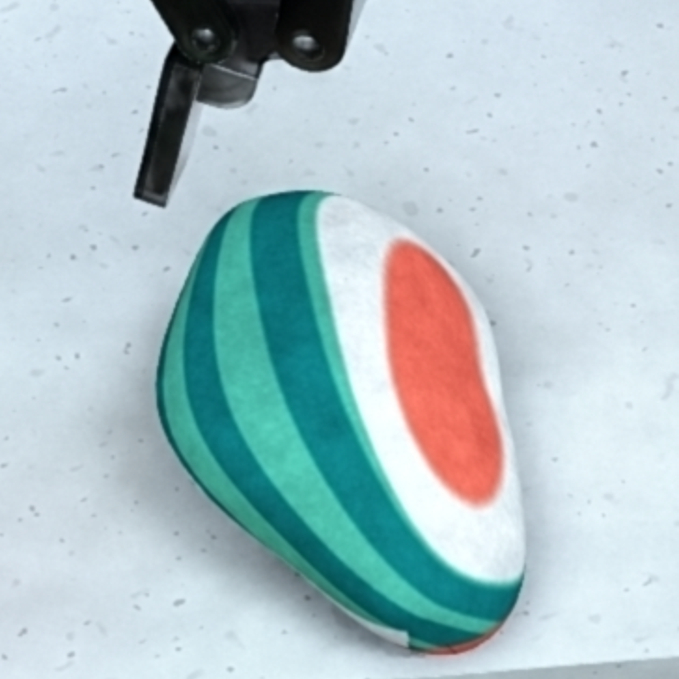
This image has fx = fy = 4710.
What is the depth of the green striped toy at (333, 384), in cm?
106.6
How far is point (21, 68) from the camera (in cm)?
118.9
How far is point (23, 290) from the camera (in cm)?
113.2
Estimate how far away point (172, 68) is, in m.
0.893
